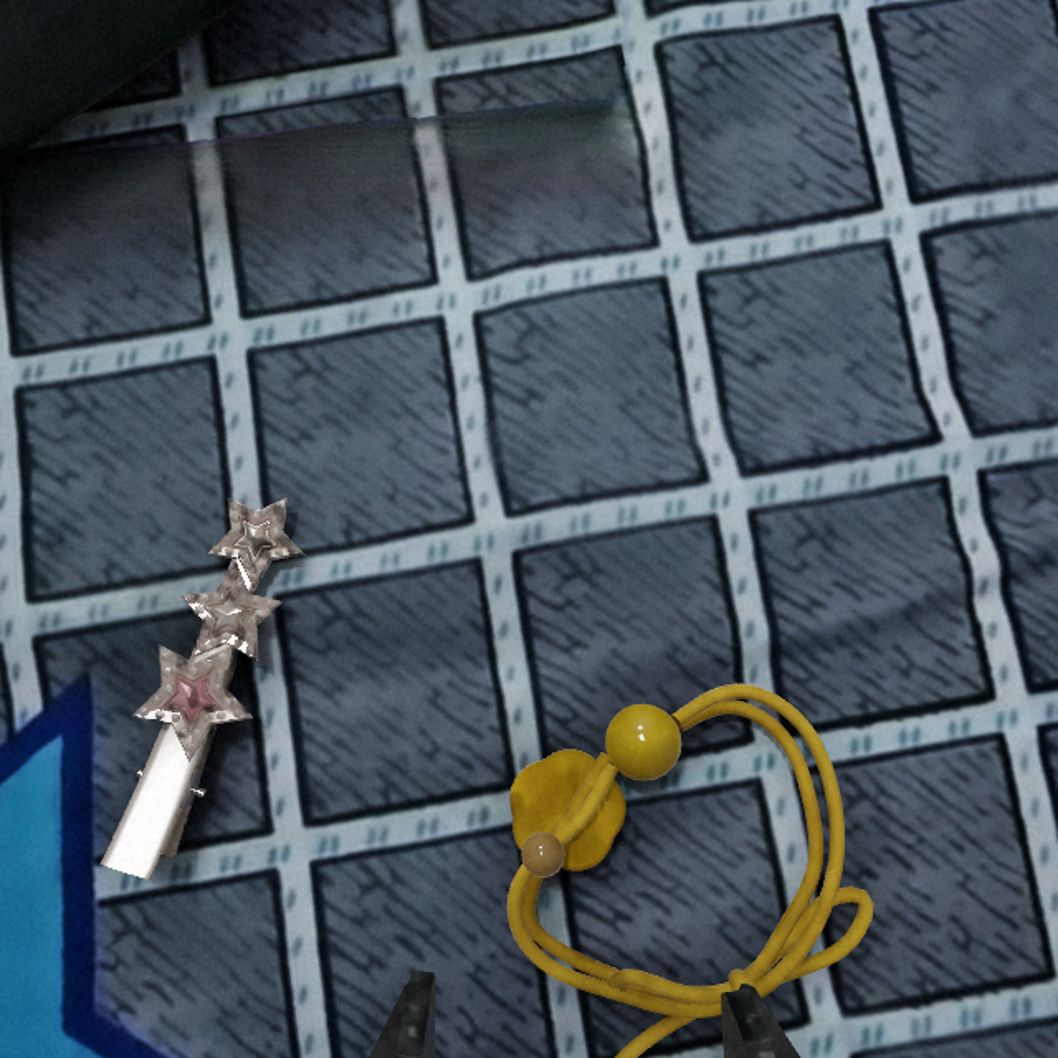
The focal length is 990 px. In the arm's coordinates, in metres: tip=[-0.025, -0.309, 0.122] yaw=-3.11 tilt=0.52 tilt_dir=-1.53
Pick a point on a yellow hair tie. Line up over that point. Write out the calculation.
Yellow hair tie: at (549, 807)
Going straight down, the gripper lands at: (567, 919)
Gap right in the image: about -0.002 m
Gap up in the image: about 0.017 m
Image right, in the arm's axes = (cos(yaw), sin(yaw)) = (cos(-3.11), sin(-3.11)) = (-1.000, -0.032)
Image up, in the arm's axes = (-sin(yaw), cos(yaw)) = (0.032, -1.000)
Move = gap right * image right + gap up * image up = -0.002 * (-1.000, -0.032) + 0.017 * (0.032, -1.000) = (0.003, -0.017) m
Goal = tip + move = (-0.025, -0.309) + (0.003, -0.017) = (-0.022, -0.326) m
Distance to move = sqrt(0.003^2 + (-0.017)^2) = 0.017 m
Lined up before the move (within 0.02 m)? 0.017 < 0.02, so yes
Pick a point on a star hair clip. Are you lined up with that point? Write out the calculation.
Star hair clip: at (171, 779)
Going straight down, the gripper lands at: (567, 919)
Gap right in the image: about -0.059 m
Gap up in the image: about 0.021 m
Image right, in the arm's axes = (cos(yaw), sin(yaw)) = (cos(-3.11), sin(-3.11)) = (-1.000, -0.032)
Image up, in the arm's axes = (-sin(yaw), cos(yaw)) = (0.032, -1.000)
Move = gap right * image right + gap up * image up = -0.059 * (-1.000, -0.032) + 0.021 * (0.032, -1.000) = (0.060, -0.019) m
Goal = tip + move = (-0.025, -0.309) + (0.060, -0.019) = (0.035, -0.328) m
Distance to move = sqrt(0.060^2 + (-0.019)^2) = 0.063 m
Lined up (within 0.02 m)? 0.063 >= 0.02, so no
